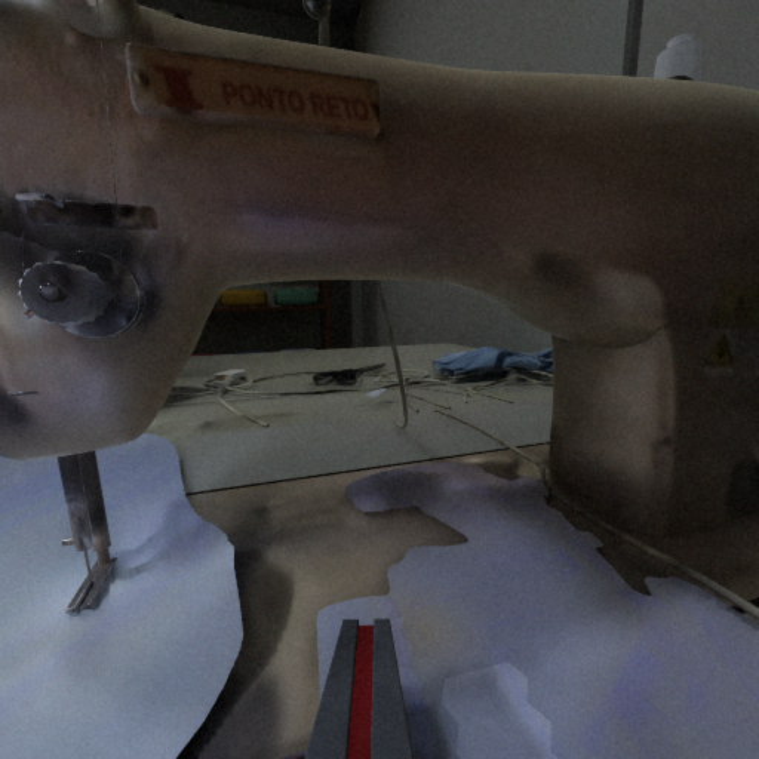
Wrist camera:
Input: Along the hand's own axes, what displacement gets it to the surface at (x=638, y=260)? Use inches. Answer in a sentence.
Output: The TCP reaches the surface at (x=638, y=260) after a tool-frame translation of 4.6 inches to the right, 5.3 inches up and 2.2 inches forward.
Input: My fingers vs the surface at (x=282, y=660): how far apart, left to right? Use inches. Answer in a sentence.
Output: The arm's lateral step to align the jaws with the surface at (x=282, y=660) is 1.2 inches to the left.
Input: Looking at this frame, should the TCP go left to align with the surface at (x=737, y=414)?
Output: no
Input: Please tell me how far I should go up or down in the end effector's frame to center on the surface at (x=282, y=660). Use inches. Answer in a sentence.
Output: The up/down move of the end effector in its own frame that lines it up with the surface at (x=282, y=660) is 0.8 inches down.
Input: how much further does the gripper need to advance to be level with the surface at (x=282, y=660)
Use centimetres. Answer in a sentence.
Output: In the pointing direction, the distance still to close between the jaws and the surface at (x=282, y=660) is 2.7 centimetres.
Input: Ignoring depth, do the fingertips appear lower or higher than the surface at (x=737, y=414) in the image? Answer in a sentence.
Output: The fingertips are lower in the image.
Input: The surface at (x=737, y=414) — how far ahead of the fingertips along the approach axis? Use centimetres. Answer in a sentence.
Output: The gripper's remaining advance to be level with the surface at (x=737, y=414) is 9.5 centimetres.
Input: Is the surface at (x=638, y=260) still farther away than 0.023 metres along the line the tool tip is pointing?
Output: yes
